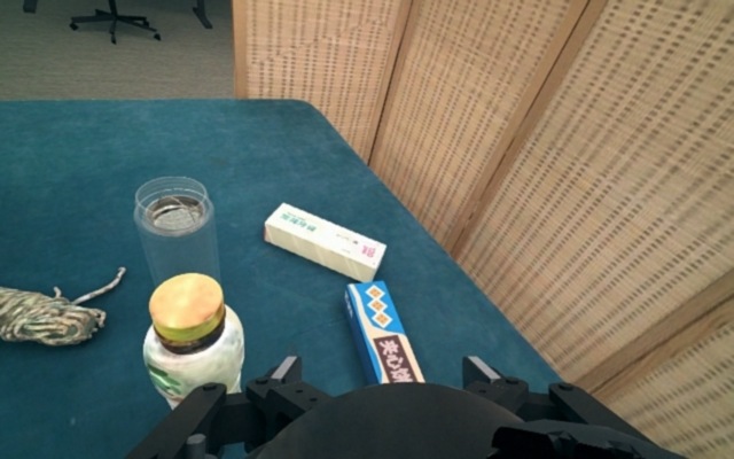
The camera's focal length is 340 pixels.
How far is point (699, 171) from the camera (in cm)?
55.9
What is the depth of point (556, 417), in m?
0.126
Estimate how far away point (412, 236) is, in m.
0.642
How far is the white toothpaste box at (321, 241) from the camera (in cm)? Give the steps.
True size: about 18.9 cm
Opposite edges: (267, 219), (379, 265)
Size in pixels = sqrt((379 - 267)^2 + (265 - 219)^2) = 121 px
Distance from the camera = focal length * true size / size in pixels = 340 * 18.9 / 121 = 53.1 cm
